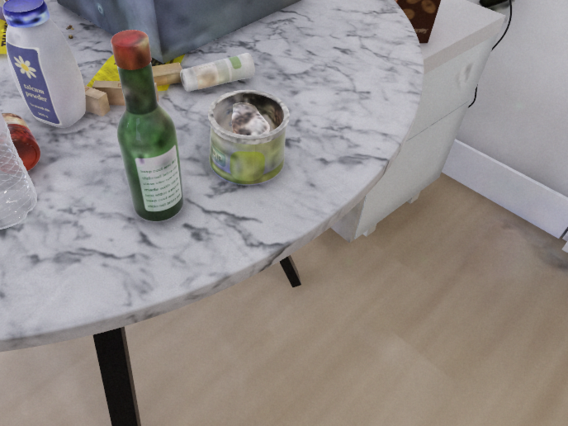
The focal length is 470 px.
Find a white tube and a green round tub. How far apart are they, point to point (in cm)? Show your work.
White tube: pixel (215, 73), depth ≈ 58.8 cm
Green round tub: pixel (244, 123), depth ≈ 47.6 cm
Gap across the image ≈ 8.7 cm
Depth gap = 58.8 - 47.6 = 11.2 cm
Distance = √(gap across the image² + depth gap²) = √(8.7² + 11.2²) = 14.2 cm
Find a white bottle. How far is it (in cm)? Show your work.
Location: (39, 51)
Opposite edges: (27, 27), (67, 127)
Size in pixels = √((67 - 27)² + (127 - 27)²) = 108 px
Real size ≈ 11.6 cm
Distance = focal length · real size / size in pixels = 470 · 11.6 / 108 = 50.5 cm
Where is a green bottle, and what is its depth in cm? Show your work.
Location: (161, 197)
Opposite edges: (119, 146), (177, 139)
Size in pixels = √((177 - 119)² + (146 - 139)²) = 58 px
Real size ≈ 4.8 cm
Distance = focal length · real size / size in pixels = 470 · 4.8 / 58 = 38.9 cm
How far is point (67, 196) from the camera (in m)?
0.47
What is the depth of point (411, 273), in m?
1.31
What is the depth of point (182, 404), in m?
1.05
